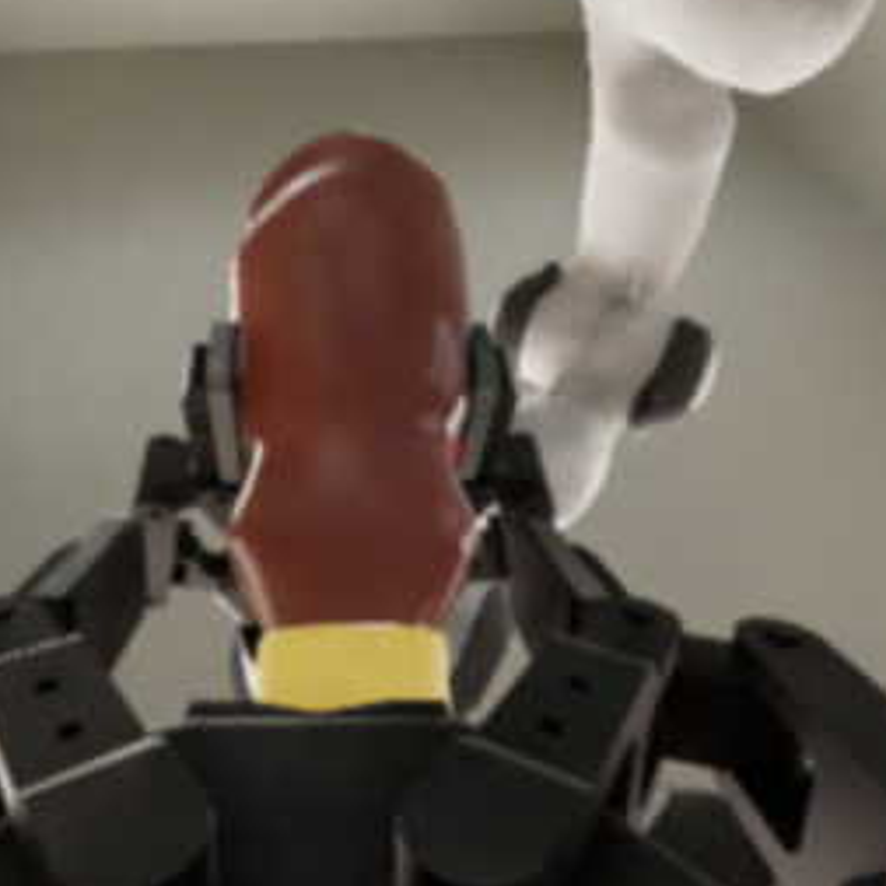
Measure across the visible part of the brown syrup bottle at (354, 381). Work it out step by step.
Physical size: about 5.1 cm
Opposite edges: (241, 381), (464, 381)
Apparent size = 464 - 241 = 223 px
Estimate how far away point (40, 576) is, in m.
0.12
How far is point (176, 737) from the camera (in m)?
0.08
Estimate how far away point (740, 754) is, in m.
0.10
